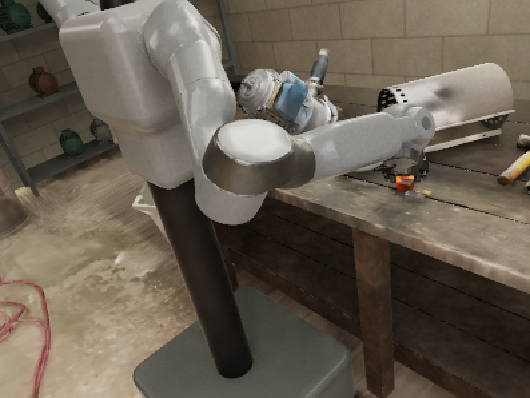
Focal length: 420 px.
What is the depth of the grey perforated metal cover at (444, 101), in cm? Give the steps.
Real span ~ 18.9 cm
Edge pixels: (438, 74), (455, 145)
Span in pixels = sqrt((455 - 438)**2 + (145 - 74)**2) = 73 px
Distance from the camera = focal length * real span / span in pixels = 420 * 18.9 / 73 = 108.7 cm
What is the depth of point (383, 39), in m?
2.253
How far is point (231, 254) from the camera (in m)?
2.029
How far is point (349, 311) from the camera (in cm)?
149.6
